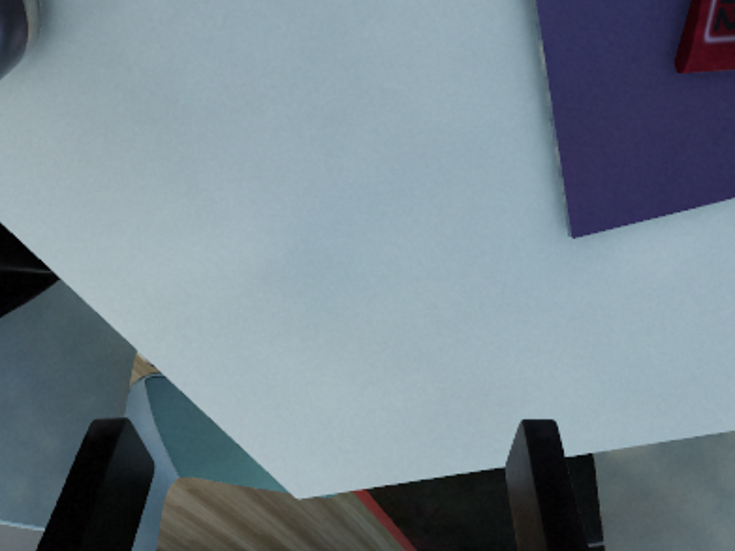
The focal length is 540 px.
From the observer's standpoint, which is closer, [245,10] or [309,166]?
[245,10]

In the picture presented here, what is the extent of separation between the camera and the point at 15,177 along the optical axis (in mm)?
351

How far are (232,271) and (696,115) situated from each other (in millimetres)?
313

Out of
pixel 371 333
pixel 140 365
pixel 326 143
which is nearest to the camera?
pixel 326 143

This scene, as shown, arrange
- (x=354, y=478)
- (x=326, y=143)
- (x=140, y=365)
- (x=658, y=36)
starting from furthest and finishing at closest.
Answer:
(x=140, y=365)
(x=354, y=478)
(x=326, y=143)
(x=658, y=36)

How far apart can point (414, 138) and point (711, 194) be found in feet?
0.611

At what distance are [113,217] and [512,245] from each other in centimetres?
27.6

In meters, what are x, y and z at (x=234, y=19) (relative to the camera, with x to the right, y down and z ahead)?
(-0.068, -0.131, 0.282)

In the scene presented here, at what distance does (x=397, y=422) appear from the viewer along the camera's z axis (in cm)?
54.3

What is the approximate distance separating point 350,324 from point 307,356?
0.190 feet

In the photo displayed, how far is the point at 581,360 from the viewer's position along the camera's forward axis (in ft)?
1.537

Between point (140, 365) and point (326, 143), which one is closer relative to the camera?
point (326, 143)

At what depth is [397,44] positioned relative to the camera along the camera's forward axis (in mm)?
288

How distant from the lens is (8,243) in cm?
49.1

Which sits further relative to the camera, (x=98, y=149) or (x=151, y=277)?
(x=151, y=277)

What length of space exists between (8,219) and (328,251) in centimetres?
21.9

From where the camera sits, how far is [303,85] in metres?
0.305

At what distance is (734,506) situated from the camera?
87.5cm

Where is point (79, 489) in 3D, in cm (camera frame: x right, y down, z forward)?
(-5.1, 3.8, 9.7)

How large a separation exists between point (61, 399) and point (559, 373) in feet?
1.957

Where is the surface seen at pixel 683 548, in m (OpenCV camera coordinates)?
(0.526, 0.454, 0.883)

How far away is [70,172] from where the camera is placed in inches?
13.67

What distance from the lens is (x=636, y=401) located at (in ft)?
1.675
